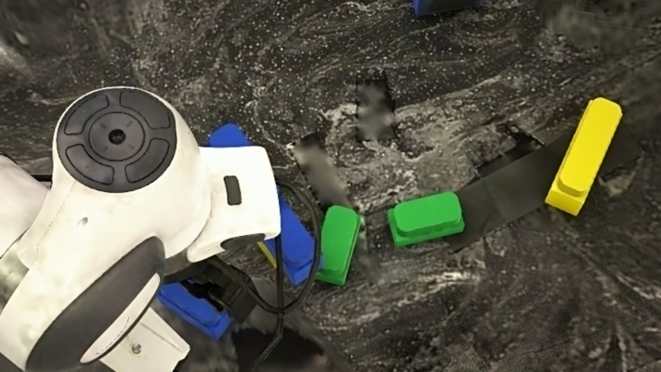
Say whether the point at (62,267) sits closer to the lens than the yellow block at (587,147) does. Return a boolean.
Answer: true
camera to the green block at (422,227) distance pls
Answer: approx. 1148 millimeters
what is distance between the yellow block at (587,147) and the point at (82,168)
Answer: approx. 546 millimeters
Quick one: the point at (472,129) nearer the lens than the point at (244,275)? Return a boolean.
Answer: false
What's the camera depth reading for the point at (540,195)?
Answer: approx. 1196 millimeters
